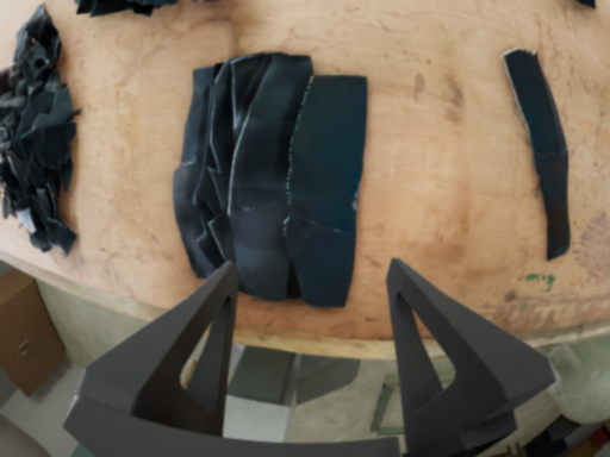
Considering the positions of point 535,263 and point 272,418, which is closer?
point 535,263

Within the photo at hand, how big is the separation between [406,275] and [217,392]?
0.083 m

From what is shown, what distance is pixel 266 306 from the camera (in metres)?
0.265

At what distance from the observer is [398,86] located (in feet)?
0.569

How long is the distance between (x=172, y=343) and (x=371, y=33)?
0.220 meters

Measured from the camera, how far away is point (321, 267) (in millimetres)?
227

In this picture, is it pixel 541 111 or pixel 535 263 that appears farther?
pixel 535 263

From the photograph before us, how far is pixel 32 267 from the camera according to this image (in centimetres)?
37.4

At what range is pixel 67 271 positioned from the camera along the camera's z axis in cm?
31.7

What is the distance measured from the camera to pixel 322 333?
0.883ft

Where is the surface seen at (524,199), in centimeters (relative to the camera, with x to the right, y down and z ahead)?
(20.0, -2.6, 18.5)

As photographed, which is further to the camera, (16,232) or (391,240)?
(16,232)

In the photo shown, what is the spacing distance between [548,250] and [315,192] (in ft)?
0.812

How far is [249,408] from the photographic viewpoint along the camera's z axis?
0.401m

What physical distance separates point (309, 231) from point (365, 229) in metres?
0.047

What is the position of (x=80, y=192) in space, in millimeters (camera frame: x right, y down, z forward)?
(-283, -46, 253)

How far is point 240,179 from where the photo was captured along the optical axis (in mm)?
193

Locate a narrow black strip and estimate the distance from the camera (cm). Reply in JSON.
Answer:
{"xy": [542, 118], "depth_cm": 15.2}
